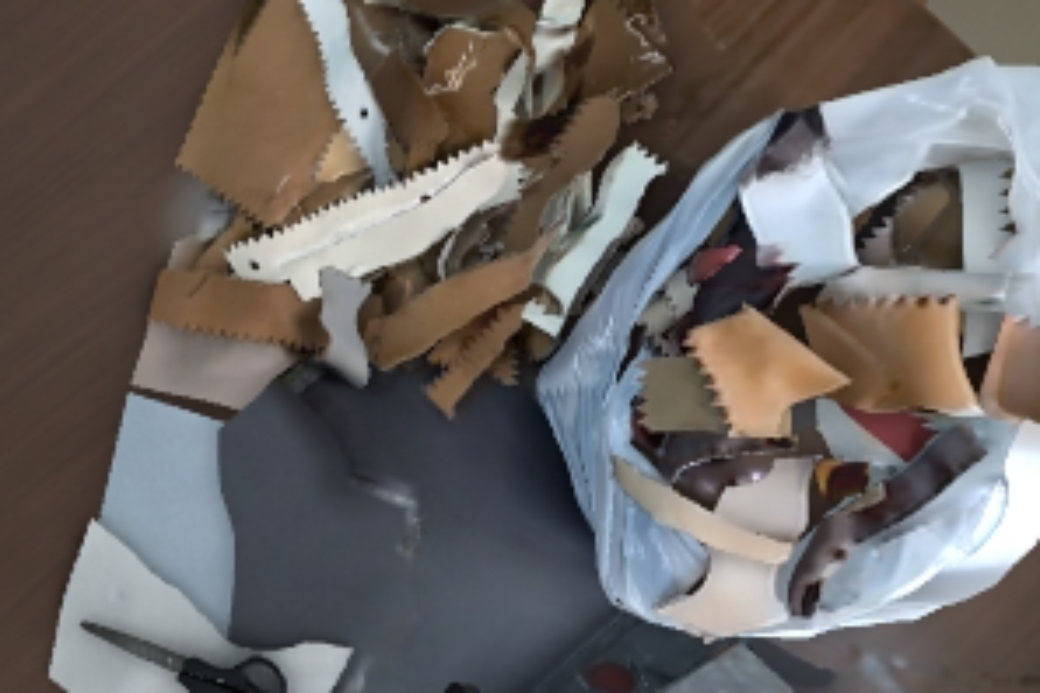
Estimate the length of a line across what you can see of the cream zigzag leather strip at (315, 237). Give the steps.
Physical span: about 16.8 cm
Edge pixels: (237, 272), (458, 176)
Span in pixels = sqrt((458 - 237)^2 + (272 - 176)^2) = 241 px
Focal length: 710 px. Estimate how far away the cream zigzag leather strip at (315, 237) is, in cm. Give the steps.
Distance = focal length * physical span / span in pixels = 710 * 16.8 / 241 = 49.5 cm
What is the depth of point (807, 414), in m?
0.362
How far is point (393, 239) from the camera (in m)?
0.471
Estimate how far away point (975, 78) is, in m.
0.350
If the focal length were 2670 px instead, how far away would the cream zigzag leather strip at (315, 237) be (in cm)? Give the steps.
Distance = focal length * physical span / span in pixels = 2670 * 16.8 / 241 = 186.1 cm
